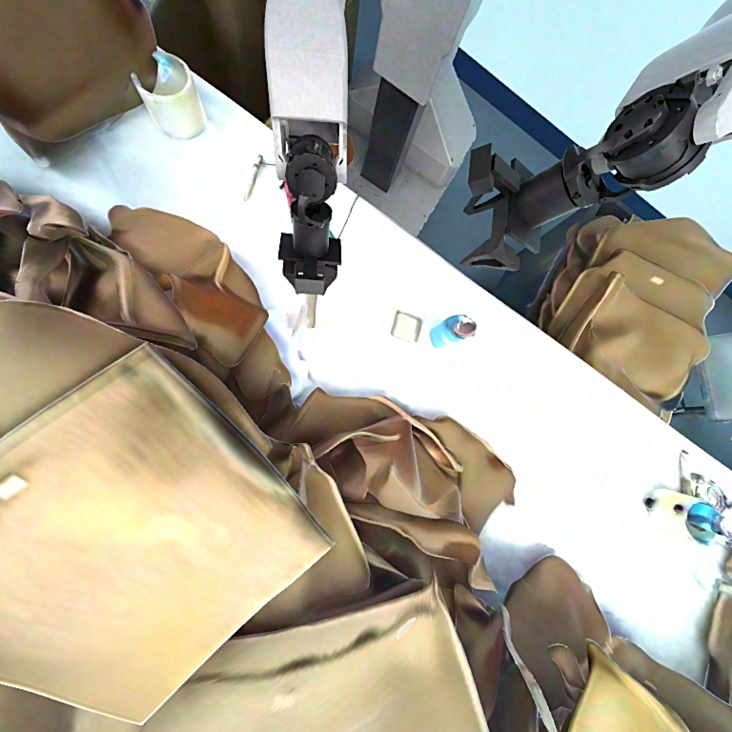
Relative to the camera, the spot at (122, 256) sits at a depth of 39.0 cm.
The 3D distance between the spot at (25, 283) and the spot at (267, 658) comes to 48.2 cm.
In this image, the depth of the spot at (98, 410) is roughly 26.5 cm.
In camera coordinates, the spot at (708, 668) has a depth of 62.2 cm.
